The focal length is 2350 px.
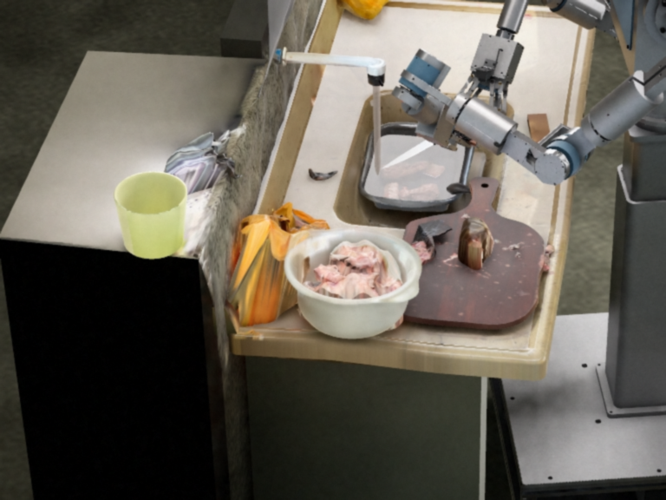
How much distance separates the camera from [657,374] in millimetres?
5028

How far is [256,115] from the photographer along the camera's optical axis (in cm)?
461.0

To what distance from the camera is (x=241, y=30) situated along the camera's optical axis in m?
4.74

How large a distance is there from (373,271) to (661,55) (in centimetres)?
68.3

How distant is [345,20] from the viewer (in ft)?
17.44

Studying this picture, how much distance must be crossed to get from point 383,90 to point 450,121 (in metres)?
0.72

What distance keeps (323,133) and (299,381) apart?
613 millimetres

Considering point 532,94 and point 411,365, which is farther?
point 532,94

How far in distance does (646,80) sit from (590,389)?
3.617ft

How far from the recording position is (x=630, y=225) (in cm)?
478.3

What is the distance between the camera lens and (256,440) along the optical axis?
15.514 ft

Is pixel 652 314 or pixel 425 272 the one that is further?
pixel 652 314

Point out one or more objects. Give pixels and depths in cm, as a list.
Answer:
- yellow-green tub [140, 208]: 428.2 cm
- orange plastic bag [254, 269]: 442.1 cm
- white tap [373, 69]: 473.0 cm
- white colander [357, 312]: 434.3 cm

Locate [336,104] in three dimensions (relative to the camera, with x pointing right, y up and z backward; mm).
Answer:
(8, 312, -5044)

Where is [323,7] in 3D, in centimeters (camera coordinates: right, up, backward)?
(-2.2, 53.9, -522.3)

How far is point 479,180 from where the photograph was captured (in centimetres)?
477.2

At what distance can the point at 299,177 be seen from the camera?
4.83 m

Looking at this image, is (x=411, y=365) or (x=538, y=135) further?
(x=538, y=135)
